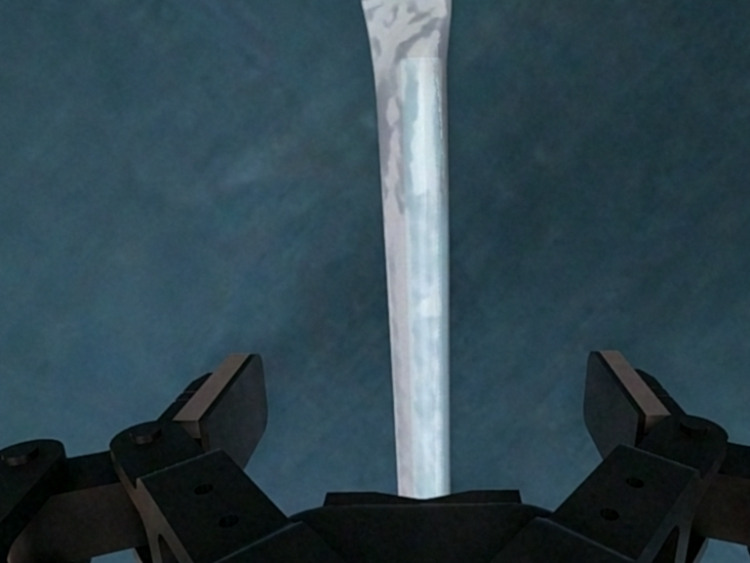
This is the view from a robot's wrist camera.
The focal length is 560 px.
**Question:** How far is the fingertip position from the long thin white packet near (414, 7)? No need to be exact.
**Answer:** ~9 centimeters

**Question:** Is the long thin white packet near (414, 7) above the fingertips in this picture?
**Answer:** yes

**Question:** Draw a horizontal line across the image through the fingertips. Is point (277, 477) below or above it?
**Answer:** below

